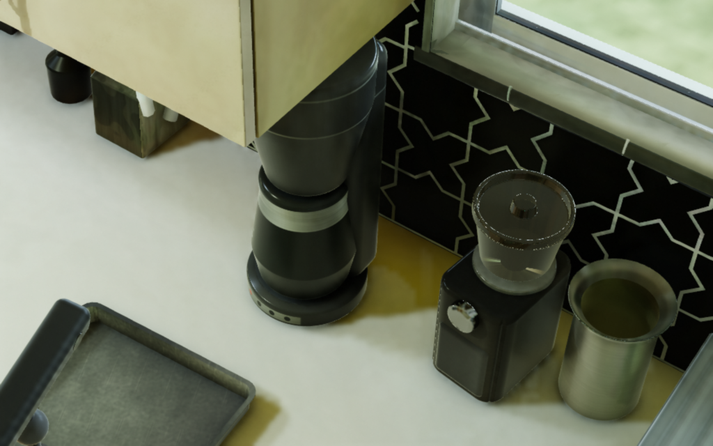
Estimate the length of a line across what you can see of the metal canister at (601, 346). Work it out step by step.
Actual size ≈ 20.9 cm
Opposite edges: (574, 410), (639, 263)
Size in pixels = √((639 - 574)² + (410 - 263)²) = 161 px
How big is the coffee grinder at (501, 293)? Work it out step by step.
Actual size ≈ 30.3 cm
Opposite edges: (478, 399), (528, 170)
Size in pixels = √((528 - 478)² + (399 - 170)²) = 234 px
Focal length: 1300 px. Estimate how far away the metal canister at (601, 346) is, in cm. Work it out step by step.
Distance from the camera = focal length × actual size / size in pixels = 1300 × 20.9 / 161 = 168.8 cm
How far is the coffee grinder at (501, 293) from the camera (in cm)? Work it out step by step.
Distance from the camera = focal length × actual size / size in pixels = 1300 × 30.3 / 234 = 168.3 cm
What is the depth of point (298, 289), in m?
1.714
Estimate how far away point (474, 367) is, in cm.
163.0
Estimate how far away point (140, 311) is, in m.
1.766
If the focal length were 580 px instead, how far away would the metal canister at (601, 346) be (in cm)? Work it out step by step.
Distance from the camera = focal length × actual size / size in pixels = 580 × 20.9 / 161 = 75.3 cm
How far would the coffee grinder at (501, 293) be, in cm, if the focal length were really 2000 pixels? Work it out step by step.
Distance from the camera = focal length × actual size / size in pixels = 2000 × 30.3 / 234 = 259.0 cm
